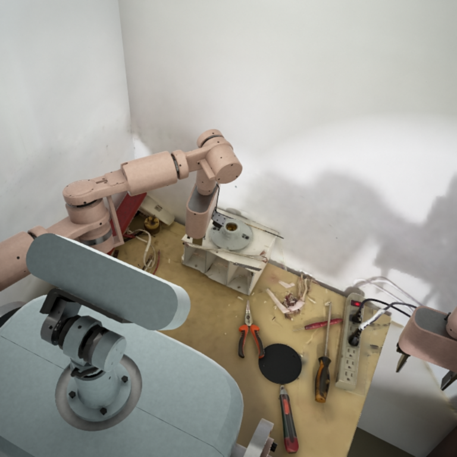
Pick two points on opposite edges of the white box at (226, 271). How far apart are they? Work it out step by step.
True size ≈ 22.6 cm
Edge pixels: (182, 261), (258, 279)
Size in pixels = √((258 − 182)² + (279 − 261)²) = 78 px
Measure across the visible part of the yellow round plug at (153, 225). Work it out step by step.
True size ≈ 5.6 cm
Edge pixels: (145, 219), (159, 231)
Size in pixels = √((159 − 145)² + (231 − 219)²) = 18 px
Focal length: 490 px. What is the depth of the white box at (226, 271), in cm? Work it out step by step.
Distance = focal length × true size ÷ size in pixels = 490 × 22.6 ÷ 78 = 142.0 cm
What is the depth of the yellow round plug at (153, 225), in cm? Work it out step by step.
Distance = focal length × true size ÷ size in pixels = 490 × 5.6 ÷ 18 = 152.4 cm
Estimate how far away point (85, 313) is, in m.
0.585
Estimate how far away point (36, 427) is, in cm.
49.4
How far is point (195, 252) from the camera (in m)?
1.407
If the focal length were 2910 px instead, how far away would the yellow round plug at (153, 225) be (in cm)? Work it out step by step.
Distance = focal length × true size ÷ size in pixels = 2910 × 5.6 ÷ 18 = 905.3 cm
